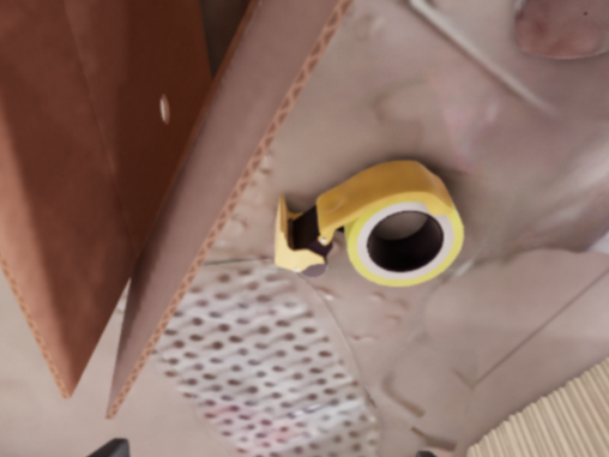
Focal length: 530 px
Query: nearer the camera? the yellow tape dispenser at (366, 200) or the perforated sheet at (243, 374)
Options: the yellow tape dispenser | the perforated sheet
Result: the yellow tape dispenser
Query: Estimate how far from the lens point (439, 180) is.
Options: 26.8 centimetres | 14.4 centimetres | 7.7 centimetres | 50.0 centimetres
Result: 50.0 centimetres
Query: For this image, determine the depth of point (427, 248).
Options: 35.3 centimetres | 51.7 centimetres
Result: 51.7 centimetres
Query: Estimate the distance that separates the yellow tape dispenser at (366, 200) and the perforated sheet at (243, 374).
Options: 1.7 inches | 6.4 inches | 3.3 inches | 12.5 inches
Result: 12.5 inches
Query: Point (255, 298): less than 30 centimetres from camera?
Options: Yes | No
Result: No
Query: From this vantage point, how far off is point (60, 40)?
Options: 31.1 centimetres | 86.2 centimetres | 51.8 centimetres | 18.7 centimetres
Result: 18.7 centimetres
